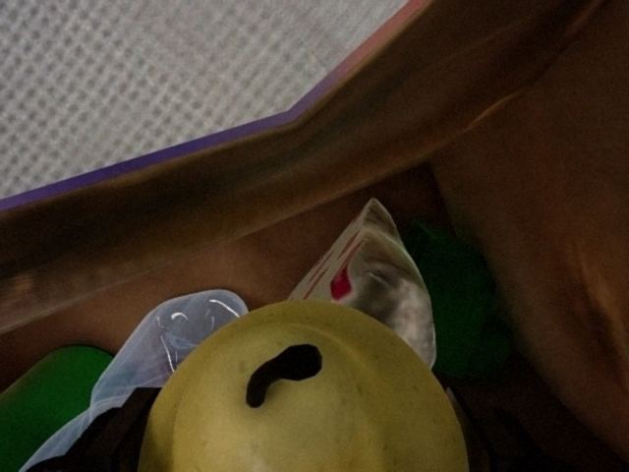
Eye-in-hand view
For the spot at pixel (584, 151) versus the spot at pixel (260, 445), closer to the camera is the spot at pixel (260, 445).
From the viewpoint of this photo, the spot at pixel (490, 259) is 26.0 centimeters away.
The camera's distance to the spot at pixel (507, 209) comes out to 20.3 centimeters.
The spot at pixel (148, 456) and the spot at pixel (490, 259) are 18.0 centimeters apart.
From the camera's viewpoint, the closer of the spot at pixel (148, 456) and the spot at pixel (137, 226) is the spot at pixel (137, 226).
The depth of the spot at pixel (359, 400) is 9.6 centimeters.
